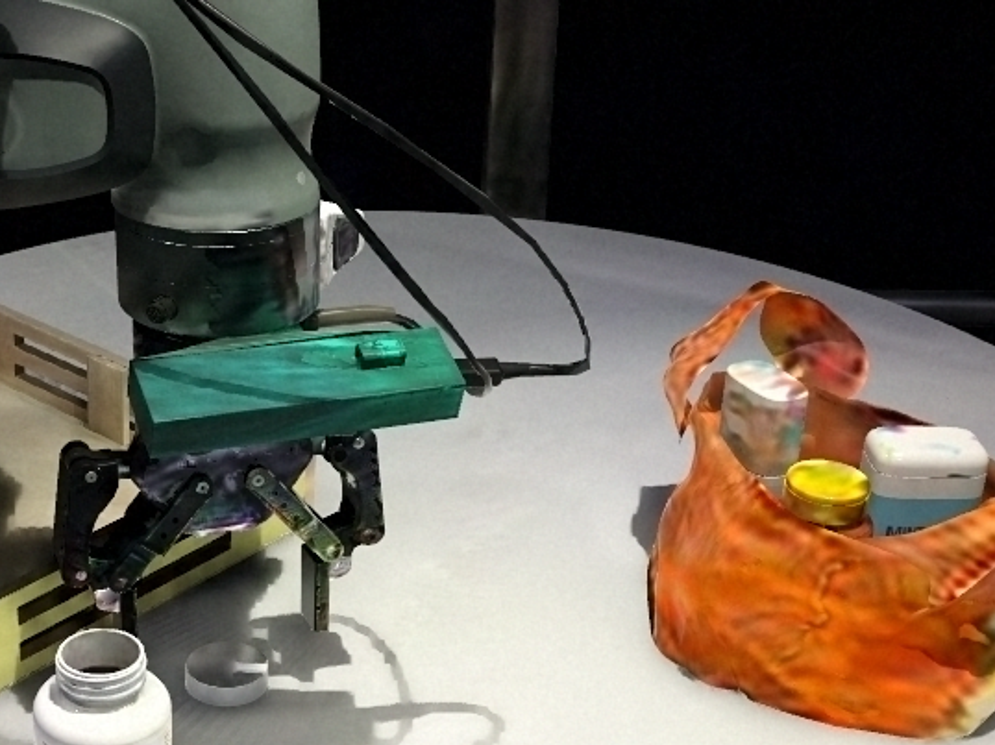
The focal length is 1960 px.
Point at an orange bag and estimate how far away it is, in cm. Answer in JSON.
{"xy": [775, 640], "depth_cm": 92.5}
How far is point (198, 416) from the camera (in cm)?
75.3
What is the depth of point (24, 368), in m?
1.24
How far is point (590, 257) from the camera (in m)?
1.44
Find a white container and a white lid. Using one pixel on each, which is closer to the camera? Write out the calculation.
White container: pixel (108, 684), depth ~ 77.7 cm
White lid: pixel (230, 681), depth ~ 92.4 cm
Compare the depths: 77.7 < 92.4
Closer: white container
